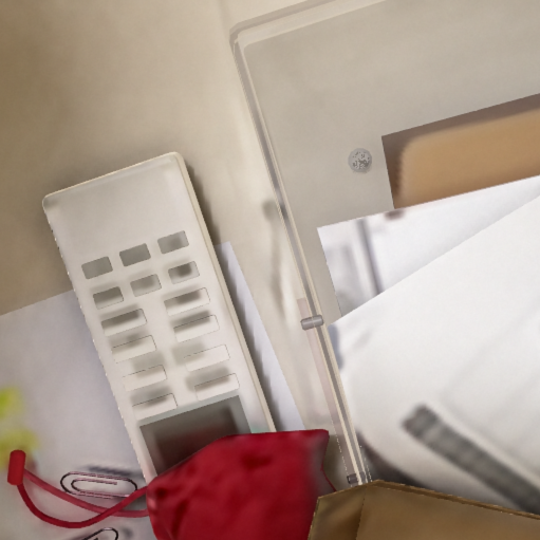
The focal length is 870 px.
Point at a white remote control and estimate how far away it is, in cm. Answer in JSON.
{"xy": [196, 336], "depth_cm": 27.3}
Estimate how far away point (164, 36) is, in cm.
27.9
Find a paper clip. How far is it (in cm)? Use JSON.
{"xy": [107, 482], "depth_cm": 30.6}
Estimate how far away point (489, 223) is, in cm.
24.5
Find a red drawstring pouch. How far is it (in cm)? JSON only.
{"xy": [245, 519], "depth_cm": 26.9}
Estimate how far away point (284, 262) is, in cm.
29.2
